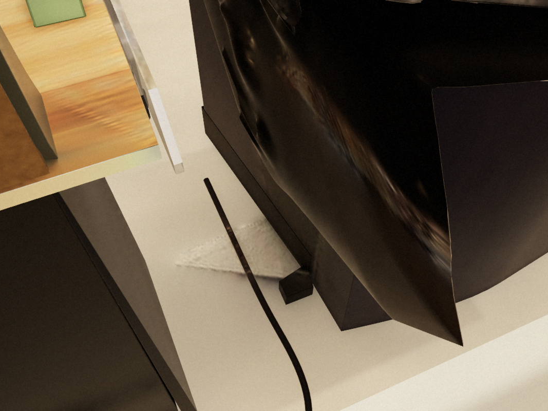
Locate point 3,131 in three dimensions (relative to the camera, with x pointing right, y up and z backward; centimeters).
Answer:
(-11.5, 3.2, -24.9)

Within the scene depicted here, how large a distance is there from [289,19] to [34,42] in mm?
150

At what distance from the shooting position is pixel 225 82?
0.77 m

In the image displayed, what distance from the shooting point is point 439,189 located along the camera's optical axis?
0.42m

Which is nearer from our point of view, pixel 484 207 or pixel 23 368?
pixel 23 368

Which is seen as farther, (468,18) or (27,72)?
(468,18)

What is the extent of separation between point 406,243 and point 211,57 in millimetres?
428

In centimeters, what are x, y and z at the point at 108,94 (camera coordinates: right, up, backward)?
(-8.8, 5.9, -30.8)

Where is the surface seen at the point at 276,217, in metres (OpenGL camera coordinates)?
(0.003, -0.017, -0.846)

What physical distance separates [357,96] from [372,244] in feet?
0.51

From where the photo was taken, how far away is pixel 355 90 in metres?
0.41

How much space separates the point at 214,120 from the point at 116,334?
0.50 meters

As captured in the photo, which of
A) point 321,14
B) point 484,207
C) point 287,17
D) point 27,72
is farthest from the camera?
point 484,207

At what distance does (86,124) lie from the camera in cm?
29.7

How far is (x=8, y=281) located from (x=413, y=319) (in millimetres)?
366

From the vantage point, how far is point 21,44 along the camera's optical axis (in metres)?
0.33

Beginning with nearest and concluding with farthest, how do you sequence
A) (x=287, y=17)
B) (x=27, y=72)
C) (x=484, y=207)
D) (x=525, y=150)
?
(x=27, y=72) → (x=287, y=17) → (x=525, y=150) → (x=484, y=207)

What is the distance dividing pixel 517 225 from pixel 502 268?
0.13 meters

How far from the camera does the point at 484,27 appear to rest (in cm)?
37.5

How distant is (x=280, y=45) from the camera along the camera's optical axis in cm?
47.8

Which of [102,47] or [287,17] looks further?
[287,17]

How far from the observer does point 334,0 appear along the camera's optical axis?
388mm

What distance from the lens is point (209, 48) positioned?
0.76 m
